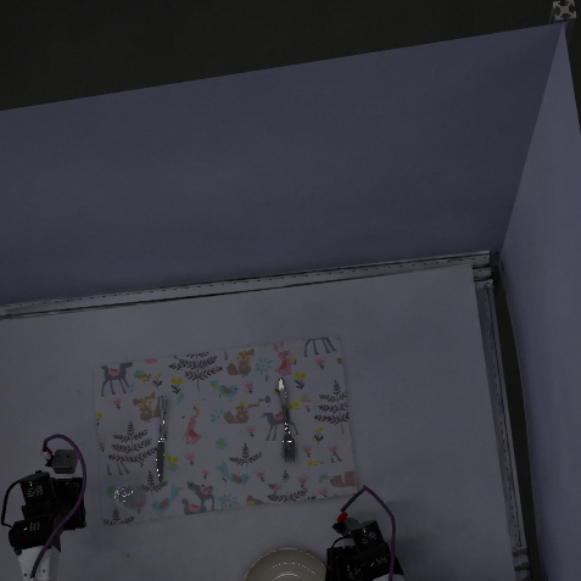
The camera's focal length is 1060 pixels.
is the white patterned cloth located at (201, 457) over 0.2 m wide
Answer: yes
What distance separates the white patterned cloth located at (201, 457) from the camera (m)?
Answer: About 2.31 m.
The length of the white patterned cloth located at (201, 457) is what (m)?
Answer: It measures roughly 0.55 m.
